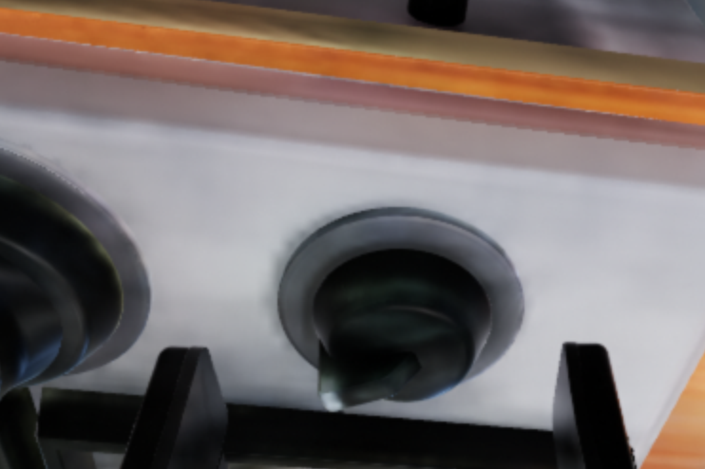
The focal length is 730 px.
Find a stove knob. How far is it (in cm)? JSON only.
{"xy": [365, 321], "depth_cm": 13.3}
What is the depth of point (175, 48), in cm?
12.7
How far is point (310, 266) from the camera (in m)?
0.14
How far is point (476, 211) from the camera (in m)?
0.14
